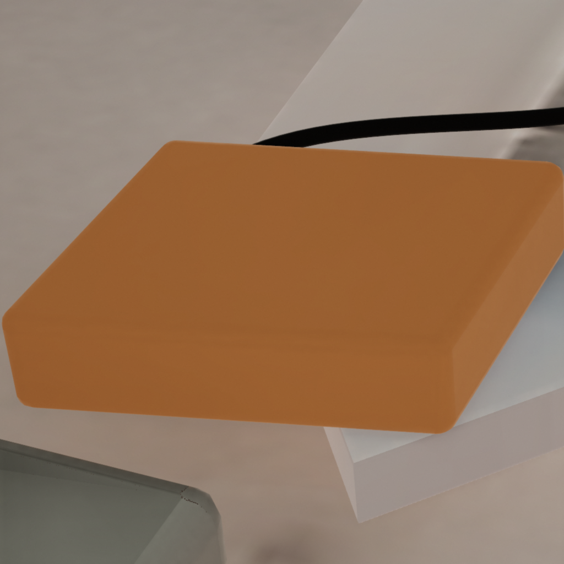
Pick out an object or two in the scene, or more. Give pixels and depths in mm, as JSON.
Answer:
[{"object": "orange rectangular block", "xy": [380, 334], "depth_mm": 494}]

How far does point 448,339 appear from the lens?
492mm

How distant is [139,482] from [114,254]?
71 mm

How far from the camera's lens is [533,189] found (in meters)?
0.54

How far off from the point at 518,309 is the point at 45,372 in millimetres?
124

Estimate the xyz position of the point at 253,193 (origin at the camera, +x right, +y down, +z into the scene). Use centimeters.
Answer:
(-0.8, -2.4, 55.1)

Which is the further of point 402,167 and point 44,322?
point 402,167

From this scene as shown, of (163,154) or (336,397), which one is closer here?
(336,397)

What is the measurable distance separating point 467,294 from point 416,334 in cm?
2.1

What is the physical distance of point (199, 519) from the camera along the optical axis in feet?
1.58

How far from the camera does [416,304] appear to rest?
50.2 cm

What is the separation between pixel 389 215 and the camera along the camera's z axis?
53.6 cm

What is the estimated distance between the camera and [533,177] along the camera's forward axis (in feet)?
1.79

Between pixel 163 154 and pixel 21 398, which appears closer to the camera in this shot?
pixel 21 398

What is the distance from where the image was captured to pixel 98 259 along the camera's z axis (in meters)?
0.53

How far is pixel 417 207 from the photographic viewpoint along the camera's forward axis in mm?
538

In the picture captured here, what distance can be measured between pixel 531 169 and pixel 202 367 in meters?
0.11

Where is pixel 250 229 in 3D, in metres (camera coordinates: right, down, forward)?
(-0.008, -0.014, 0.537)
